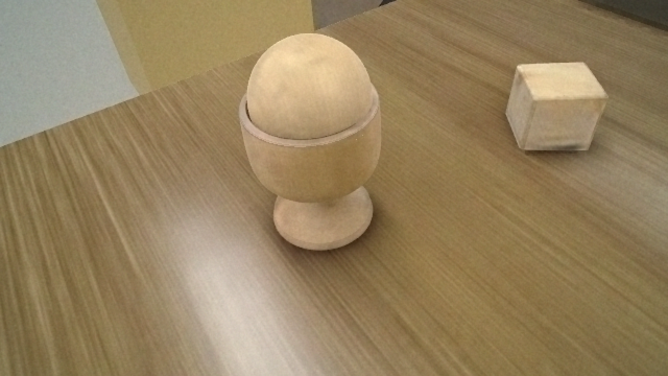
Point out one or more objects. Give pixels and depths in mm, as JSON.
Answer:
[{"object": "wooden cube", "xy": [565, 90], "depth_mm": 199}, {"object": "wooden egg cup", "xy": [312, 220], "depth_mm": 180}, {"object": "wooden ball", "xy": [282, 103], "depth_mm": 138}]

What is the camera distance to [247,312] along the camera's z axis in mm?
165

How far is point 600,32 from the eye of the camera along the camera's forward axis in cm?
28.9

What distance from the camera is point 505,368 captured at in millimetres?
145

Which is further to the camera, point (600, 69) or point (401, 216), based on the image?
point (600, 69)

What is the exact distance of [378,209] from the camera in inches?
7.71

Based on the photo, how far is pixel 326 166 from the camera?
14.6 cm

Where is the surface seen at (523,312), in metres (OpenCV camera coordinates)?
(0.064, 0.042, 0.158)

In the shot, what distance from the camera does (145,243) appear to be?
0.625 feet

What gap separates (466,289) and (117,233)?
0.142m

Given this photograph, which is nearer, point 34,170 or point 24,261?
point 24,261

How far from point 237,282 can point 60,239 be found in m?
0.083

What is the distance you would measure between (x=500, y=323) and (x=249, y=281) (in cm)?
9.0

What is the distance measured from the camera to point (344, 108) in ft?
0.460

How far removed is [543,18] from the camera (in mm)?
307

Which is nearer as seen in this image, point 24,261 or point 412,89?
point 24,261

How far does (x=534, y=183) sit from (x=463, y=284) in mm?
64

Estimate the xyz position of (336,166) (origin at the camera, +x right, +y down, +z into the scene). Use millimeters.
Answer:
(1, -7, 148)
